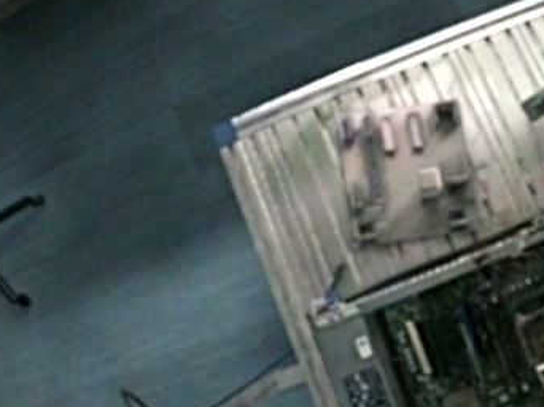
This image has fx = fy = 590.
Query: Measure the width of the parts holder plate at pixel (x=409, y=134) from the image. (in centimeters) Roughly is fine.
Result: 21
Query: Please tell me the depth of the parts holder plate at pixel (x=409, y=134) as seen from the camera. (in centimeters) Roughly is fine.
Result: 94
